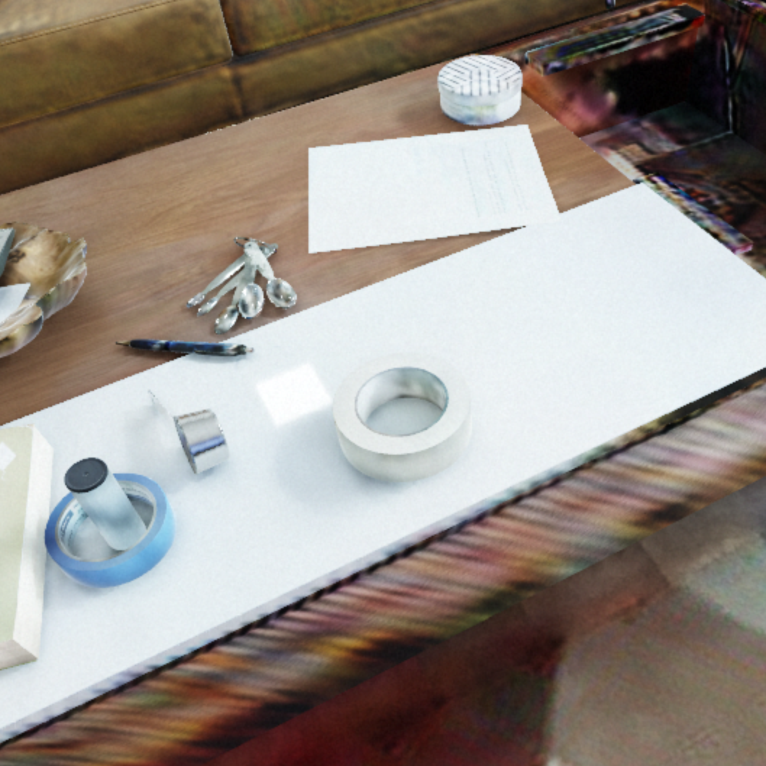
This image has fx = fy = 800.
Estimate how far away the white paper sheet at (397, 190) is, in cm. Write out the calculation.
Actual size ~ 27.7 cm
Endpoints: (308, 200), (544, 174)
Size in pixels = sqrt((544 - 308)**2 + (200 - 174)**2) = 237 px
Distance from the camera = focal length * actual size / size in pixels = 800 * 27.7 / 237 = 93.5 cm
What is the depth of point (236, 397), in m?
0.74
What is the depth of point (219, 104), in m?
1.50
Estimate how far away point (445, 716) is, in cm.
95.1
